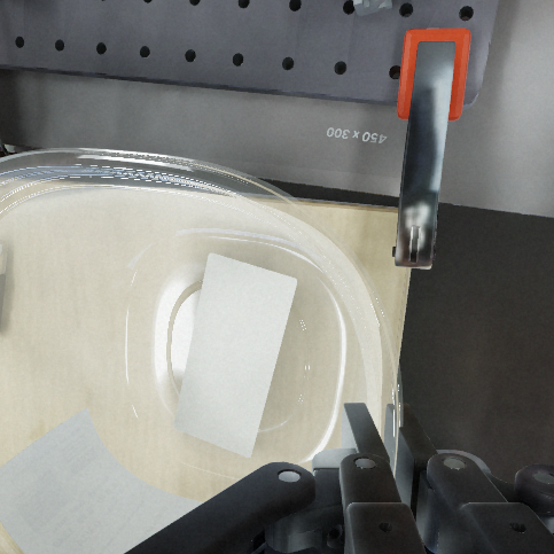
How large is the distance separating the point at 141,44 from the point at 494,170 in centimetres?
18.6

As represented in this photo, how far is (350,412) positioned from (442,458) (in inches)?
1.46

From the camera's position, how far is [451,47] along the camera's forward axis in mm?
227

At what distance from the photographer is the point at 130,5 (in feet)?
0.903

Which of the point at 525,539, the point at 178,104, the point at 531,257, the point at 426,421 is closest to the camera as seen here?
the point at 525,539

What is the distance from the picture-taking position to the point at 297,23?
0.253 meters

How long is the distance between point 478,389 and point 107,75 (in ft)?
2.960

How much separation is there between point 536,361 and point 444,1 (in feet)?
2.829

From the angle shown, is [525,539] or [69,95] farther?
[69,95]

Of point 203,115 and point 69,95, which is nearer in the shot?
point 203,115

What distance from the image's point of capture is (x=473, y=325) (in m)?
0.967

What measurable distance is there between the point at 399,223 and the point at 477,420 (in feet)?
2.911

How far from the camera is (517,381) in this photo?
959mm

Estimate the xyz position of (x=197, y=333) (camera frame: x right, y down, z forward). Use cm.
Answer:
(-4.1, 3.0, 27.2)

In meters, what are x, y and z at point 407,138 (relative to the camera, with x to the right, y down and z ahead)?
(0.056, -0.058, 0.227)

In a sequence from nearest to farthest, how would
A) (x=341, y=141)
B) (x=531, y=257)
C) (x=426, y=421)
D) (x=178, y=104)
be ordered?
(x=341, y=141)
(x=178, y=104)
(x=531, y=257)
(x=426, y=421)

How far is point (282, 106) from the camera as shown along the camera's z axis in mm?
272

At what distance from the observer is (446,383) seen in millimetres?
997

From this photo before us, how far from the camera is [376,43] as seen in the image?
0.244 m

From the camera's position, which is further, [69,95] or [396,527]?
[69,95]

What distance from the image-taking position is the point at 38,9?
290 millimetres

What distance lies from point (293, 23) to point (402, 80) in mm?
60

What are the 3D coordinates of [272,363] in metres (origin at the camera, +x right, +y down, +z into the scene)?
(-0.002, 0.044, 0.261)
